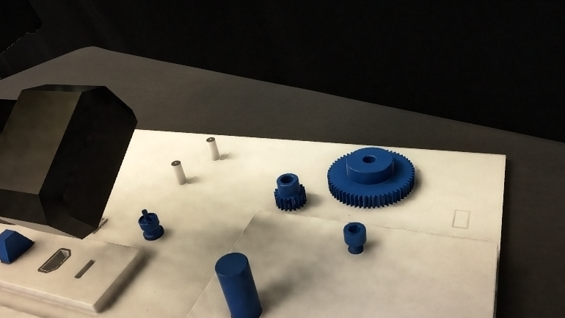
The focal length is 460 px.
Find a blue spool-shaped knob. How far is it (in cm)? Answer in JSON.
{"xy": [154, 233], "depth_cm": 32.0}
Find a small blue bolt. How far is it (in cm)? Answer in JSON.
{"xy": [354, 232], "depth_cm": 26.1}
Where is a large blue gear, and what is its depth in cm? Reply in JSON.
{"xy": [369, 184], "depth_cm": 31.8}
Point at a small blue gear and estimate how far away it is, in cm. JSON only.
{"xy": [294, 197], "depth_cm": 31.9}
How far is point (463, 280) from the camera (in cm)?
23.5
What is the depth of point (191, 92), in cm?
53.9
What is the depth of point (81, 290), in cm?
27.9
